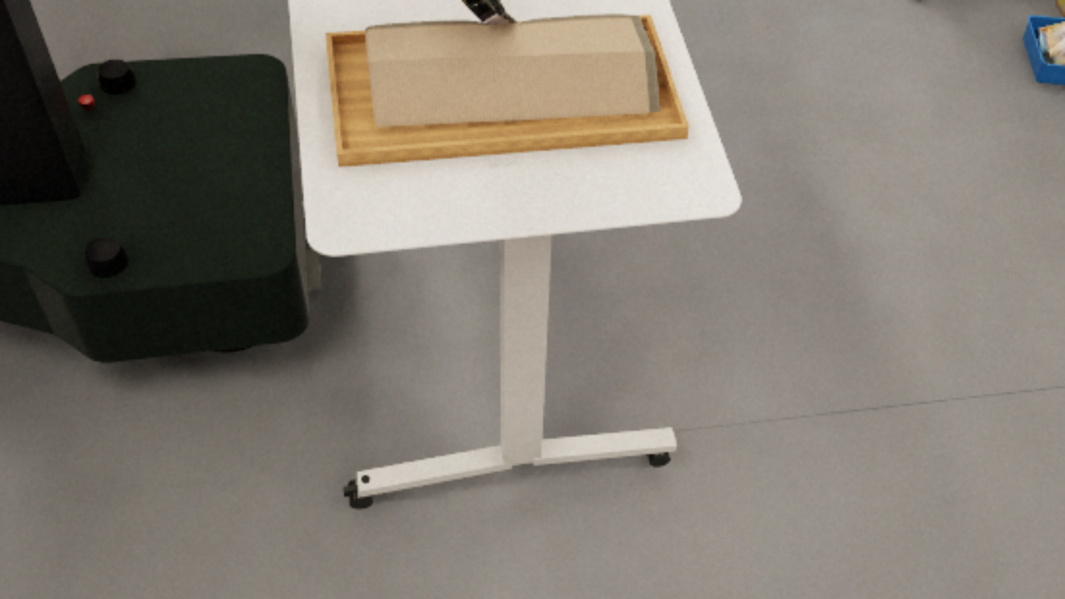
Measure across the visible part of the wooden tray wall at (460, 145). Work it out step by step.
Physical size ≈ 49.2 cm
Edge pixels: (336, 156), (684, 128)
Apparent size = √((684 − 336)² + (156 − 128)²) = 349 px
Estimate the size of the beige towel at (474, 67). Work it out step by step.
Physical size ≈ 41.0 cm
Edge pixels: (369, 73), (654, 59)
Apparent size = √((654 − 369)² + (73 − 59)²) = 285 px
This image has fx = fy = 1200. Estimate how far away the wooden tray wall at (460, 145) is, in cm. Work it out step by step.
Depth = focal length × physical size / apparent size = 1200 × 49.2 / 349 = 169.2 cm
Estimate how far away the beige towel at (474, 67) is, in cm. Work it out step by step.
Depth = focal length × physical size / apparent size = 1200 × 41.0 / 285 = 172.6 cm
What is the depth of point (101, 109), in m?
2.315
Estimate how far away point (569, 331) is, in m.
2.532
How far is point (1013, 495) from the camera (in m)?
2.412
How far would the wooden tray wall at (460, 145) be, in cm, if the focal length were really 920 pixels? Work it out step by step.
Depth = focal length × physical size / apparent size = 920 × 49.2 / 349 = 129.7 cm
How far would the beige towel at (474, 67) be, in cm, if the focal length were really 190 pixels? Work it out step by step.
Depth = focal length × physical size / apparent size = 190 × 41.0 / 285 = 27.3 cm
